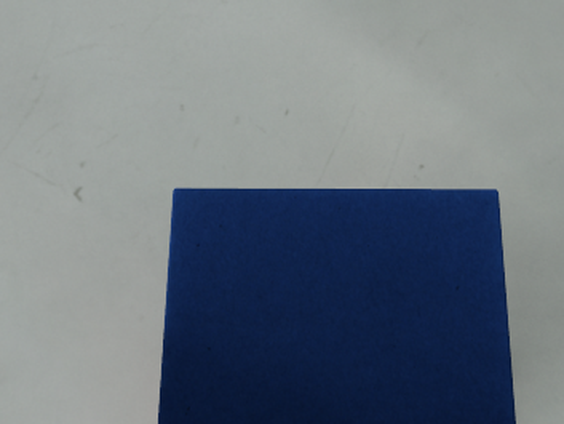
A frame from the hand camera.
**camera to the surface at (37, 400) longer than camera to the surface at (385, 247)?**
Yes

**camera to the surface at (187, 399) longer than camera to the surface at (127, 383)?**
No

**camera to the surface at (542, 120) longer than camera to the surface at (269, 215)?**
Yes

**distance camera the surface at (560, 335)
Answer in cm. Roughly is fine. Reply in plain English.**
Close to 24 cm.

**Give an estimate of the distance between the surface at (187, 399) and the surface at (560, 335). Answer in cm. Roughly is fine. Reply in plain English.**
Roughly 19 cm.

